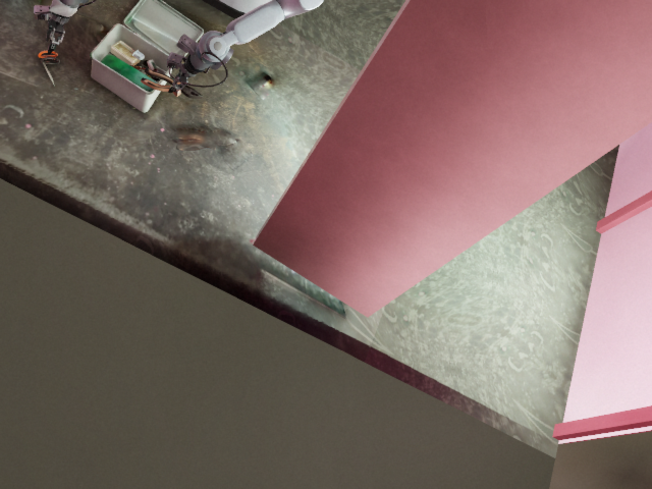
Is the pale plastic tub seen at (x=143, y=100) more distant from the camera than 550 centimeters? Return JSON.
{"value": false}

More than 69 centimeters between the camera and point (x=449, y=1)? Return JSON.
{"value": true}

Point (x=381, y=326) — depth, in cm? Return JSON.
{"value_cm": 236}

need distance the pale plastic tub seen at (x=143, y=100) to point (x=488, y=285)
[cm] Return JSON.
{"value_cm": 147}

